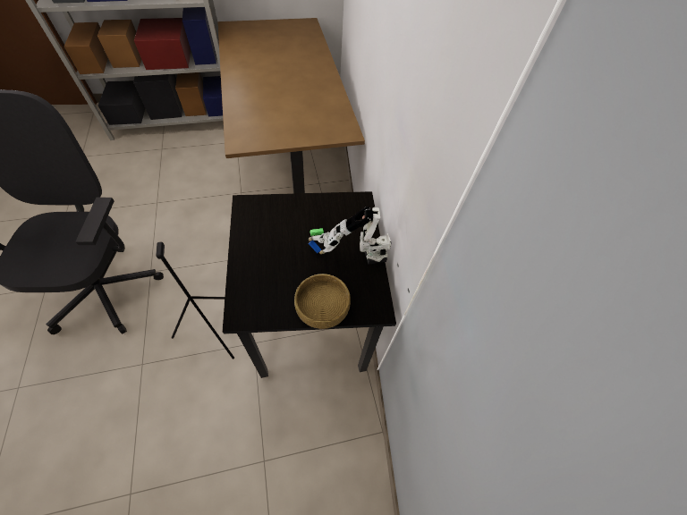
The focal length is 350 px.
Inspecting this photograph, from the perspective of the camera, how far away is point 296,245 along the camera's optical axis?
147.5cm

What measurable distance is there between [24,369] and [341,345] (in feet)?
5.56

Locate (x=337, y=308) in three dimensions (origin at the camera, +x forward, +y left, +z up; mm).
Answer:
(1315, 22, -195)

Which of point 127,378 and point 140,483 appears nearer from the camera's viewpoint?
point 140,483

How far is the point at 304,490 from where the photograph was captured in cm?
162.0

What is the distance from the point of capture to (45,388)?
1.80 m

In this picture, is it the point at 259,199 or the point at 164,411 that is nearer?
the point at 259,199

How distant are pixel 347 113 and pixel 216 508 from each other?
6.974 ft

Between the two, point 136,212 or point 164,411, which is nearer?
point 164,411

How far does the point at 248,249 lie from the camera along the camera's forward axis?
1.45 m

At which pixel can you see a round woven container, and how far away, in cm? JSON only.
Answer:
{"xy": [317, 298], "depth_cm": 133.7}

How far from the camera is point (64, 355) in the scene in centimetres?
190.0

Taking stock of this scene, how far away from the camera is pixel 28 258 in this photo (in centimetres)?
167.5

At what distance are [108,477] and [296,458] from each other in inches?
33.99

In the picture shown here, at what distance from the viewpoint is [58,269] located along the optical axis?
1.65 meters

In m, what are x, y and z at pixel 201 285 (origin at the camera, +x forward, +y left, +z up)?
(2.180, 0.891, -0.177)

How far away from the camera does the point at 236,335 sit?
6.605 feet

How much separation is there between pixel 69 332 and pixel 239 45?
2122 millimetres
